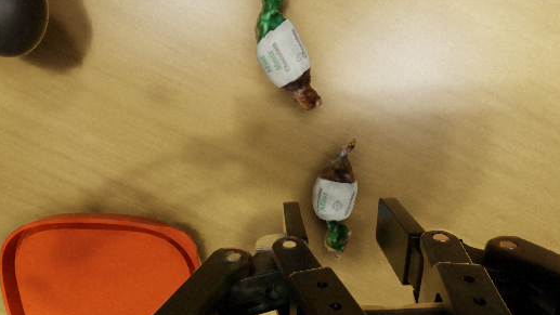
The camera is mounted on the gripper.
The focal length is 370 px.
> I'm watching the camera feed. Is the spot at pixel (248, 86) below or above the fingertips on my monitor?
Above
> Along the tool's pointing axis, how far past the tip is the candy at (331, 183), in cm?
1.8 centimetres
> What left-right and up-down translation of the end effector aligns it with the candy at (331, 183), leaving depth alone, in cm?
Left by 0.0 centimetres, then up by 1.0 centimetres
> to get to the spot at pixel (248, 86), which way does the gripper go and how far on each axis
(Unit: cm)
Left by 4.1 centimetres, then up by 5.4 centimetres, then forward by 3.4 centimetres
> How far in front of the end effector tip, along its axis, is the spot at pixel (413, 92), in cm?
3.4 centimetres
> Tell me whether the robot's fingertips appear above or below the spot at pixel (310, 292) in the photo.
Above
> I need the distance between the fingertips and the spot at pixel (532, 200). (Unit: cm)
11.5 centimetres
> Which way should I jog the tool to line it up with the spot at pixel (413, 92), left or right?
Right
